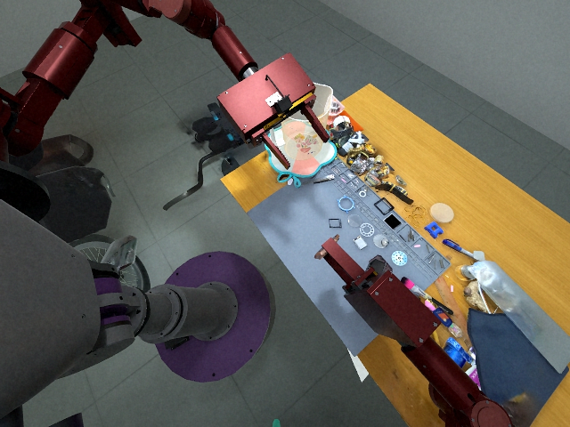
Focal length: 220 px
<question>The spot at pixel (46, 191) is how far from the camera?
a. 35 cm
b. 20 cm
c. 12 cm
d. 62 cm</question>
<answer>a. 35 cm</answer>
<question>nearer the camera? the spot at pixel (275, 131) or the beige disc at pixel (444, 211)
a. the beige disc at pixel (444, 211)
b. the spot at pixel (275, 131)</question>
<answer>a. the beige disc at pixel (444, 211)</answer>
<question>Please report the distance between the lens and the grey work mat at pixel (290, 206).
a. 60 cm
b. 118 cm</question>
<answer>a. 60 cm</answer>
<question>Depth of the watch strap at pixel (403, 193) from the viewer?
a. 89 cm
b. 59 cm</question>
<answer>b. 59 cm</answer>
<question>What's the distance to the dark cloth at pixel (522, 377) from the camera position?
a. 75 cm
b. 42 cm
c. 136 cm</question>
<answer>b. 42 cm</answer>
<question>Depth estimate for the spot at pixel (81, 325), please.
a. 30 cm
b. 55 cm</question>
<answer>a. 30 cm</answer>
